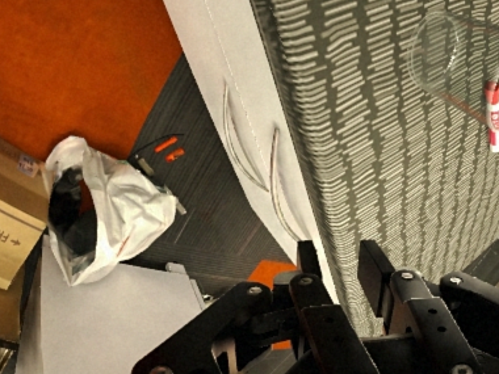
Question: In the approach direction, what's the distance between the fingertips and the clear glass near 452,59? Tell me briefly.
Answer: Around 8.4 cm to go.

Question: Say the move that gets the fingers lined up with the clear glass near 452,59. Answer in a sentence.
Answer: Move the gripper 10.3 cm to the right and 10.9 cm up.

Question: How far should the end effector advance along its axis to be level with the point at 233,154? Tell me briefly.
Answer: Approximately 36.9 cm.

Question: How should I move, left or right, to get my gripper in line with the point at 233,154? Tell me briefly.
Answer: From what I can see, left.

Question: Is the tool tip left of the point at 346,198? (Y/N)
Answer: Y

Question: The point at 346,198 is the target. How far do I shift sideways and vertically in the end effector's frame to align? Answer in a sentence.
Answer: The in-plane displacement from the gripper axis to the point at 346,198 amounts to 4.2 cm to the right and 2.1 cm down.

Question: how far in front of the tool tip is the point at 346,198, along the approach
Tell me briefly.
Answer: Approx. 16.7 cm.

